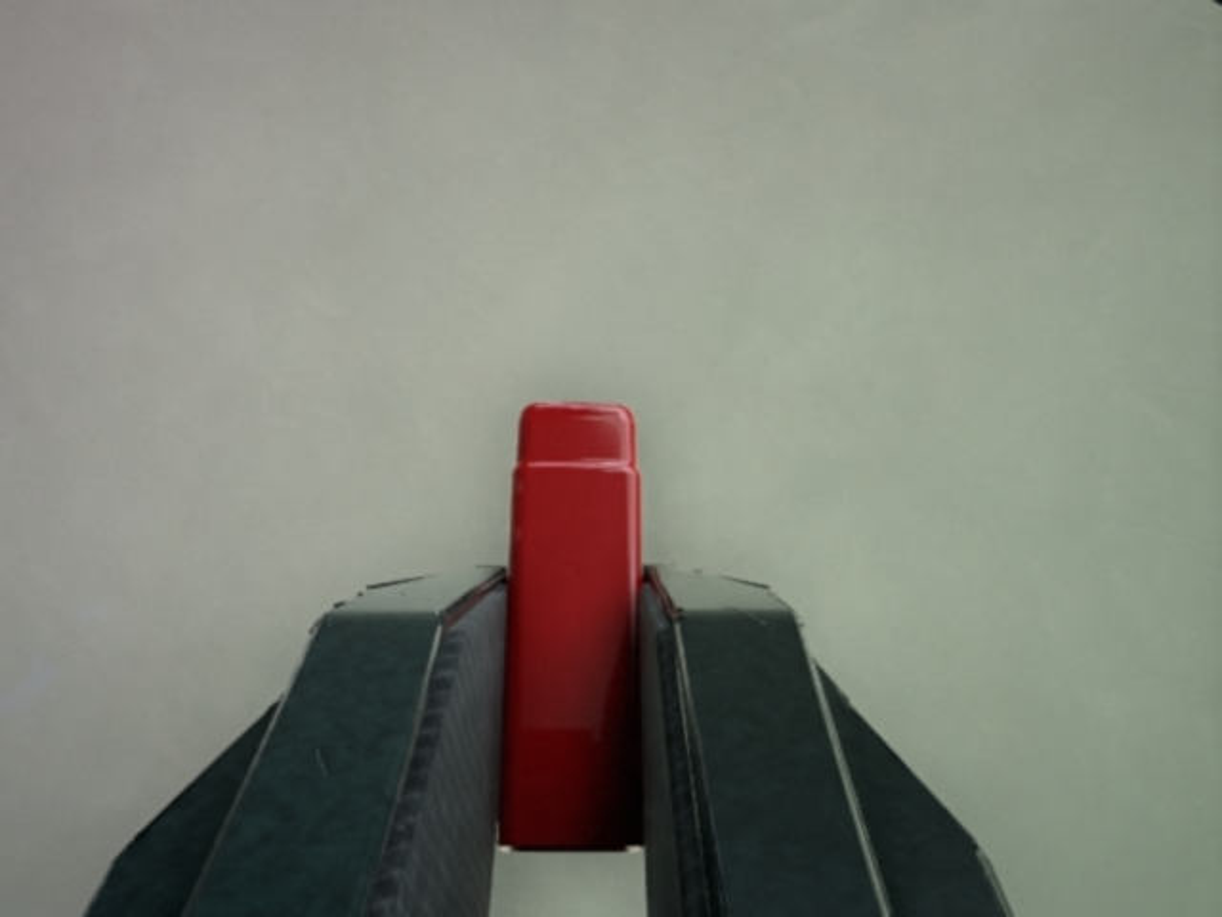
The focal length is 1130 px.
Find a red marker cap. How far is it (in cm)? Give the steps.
Pixel: (554, 788)
Opposite edges: (569, 403), (569, 851)
Apparent size = 851 − 403 = 448 px
Physical size ≈ 3.5 cm
Distance from the camera = focal length × physical size / apparent size = 1130 × 3.5 / 448 = 8.8 cm
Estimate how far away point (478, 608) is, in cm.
7.6
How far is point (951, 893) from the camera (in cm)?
5.4
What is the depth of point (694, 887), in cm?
4.7
